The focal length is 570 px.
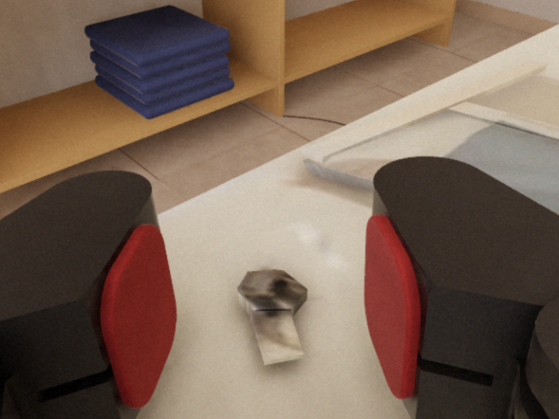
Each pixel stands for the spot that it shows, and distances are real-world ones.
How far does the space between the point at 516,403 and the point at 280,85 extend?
1742 millimetres

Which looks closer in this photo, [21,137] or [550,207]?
[550,207]

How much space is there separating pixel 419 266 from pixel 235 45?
1.856m

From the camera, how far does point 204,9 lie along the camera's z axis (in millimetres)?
1916

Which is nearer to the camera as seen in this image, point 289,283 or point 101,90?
point 289,283

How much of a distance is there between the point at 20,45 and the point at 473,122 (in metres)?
1.630

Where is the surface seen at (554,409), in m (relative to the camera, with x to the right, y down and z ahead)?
(0.038, 0.027, 0.078)

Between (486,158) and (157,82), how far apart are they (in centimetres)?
139.4

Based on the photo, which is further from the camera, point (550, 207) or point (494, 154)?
point (494, 154)

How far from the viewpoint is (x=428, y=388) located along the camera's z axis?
0.351 ft

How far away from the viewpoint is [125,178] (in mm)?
133

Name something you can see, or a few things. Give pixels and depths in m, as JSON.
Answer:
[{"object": "small metallic fastener", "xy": [277, 336], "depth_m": 0.155}]

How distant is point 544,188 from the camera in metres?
0.203

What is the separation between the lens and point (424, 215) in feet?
0.369

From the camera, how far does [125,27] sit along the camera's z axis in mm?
1600

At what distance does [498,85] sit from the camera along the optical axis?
0.269m

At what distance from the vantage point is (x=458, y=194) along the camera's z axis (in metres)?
0.118

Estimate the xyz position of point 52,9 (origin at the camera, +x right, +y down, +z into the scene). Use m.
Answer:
(-0.641, -0.567, 1.608)
